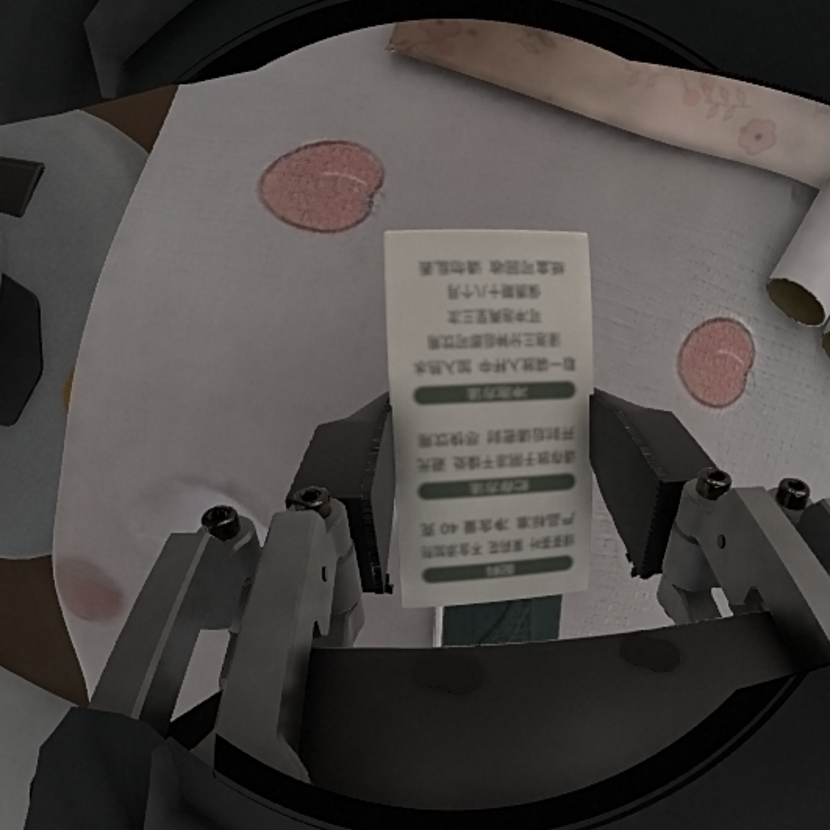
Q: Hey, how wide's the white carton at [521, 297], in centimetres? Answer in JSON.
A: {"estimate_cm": 4.5}
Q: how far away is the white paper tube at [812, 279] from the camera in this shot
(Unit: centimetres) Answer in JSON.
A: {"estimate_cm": 24.0}
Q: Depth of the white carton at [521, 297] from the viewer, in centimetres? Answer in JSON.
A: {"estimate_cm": 11.3}
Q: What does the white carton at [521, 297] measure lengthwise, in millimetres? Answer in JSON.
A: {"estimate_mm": 87}
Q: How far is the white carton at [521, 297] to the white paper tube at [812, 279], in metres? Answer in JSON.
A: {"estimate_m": 0.238}
